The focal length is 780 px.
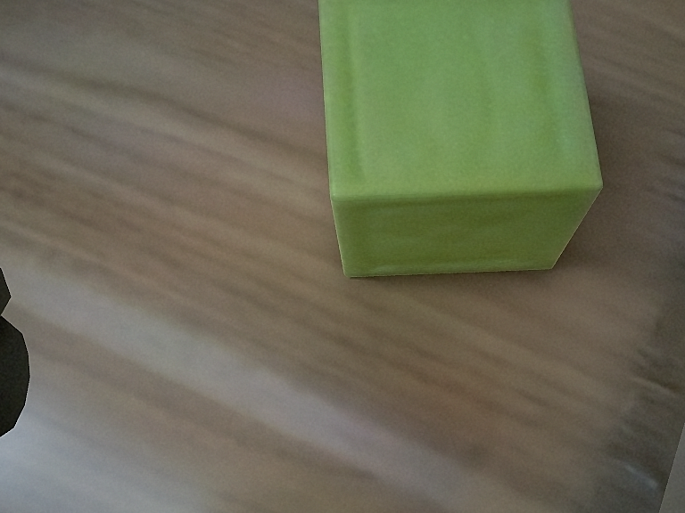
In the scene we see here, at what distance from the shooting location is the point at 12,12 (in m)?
0.244

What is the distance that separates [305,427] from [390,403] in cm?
2.2

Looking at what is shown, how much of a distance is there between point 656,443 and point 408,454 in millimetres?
62

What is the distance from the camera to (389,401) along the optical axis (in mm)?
201

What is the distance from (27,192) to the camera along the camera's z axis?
0.225 meters

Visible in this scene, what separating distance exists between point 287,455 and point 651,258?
0.359 ft

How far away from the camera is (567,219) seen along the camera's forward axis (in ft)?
0.570

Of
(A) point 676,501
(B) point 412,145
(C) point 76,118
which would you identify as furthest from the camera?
(C) point 76,118

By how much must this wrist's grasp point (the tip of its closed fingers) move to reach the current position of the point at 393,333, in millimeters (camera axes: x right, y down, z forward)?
(6, 15, 129)

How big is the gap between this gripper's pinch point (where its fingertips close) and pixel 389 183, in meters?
0.085

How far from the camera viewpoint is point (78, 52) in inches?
9.37

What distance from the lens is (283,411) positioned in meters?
0.202

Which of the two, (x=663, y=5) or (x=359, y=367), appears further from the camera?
(x=663, y=5)

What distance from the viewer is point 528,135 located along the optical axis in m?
0.162

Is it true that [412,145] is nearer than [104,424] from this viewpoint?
Yes

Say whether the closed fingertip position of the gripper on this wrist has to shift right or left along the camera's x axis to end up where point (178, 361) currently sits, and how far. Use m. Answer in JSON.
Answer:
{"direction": "left", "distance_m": 0.050}

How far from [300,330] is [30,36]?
0.409 feet

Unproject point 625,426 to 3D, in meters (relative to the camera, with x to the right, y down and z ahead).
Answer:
(0.071, 0.043, 0.195)

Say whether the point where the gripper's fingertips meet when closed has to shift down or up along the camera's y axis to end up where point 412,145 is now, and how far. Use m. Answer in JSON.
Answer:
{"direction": "up", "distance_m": 0.028}

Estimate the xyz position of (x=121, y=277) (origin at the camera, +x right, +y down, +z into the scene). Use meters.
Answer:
(-0.060, 0.006, 0.215)

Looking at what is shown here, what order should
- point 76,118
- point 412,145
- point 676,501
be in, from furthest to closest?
point 76,118, point 676,501, point 412,145

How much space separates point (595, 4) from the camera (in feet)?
0.764

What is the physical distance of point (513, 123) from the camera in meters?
0.163

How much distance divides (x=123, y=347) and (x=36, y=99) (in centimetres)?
8.1

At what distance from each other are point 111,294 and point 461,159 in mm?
106

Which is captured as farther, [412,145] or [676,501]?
[676,501]

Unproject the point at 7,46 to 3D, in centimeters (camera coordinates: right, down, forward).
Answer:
(-10.1, -6.4, 24.0)
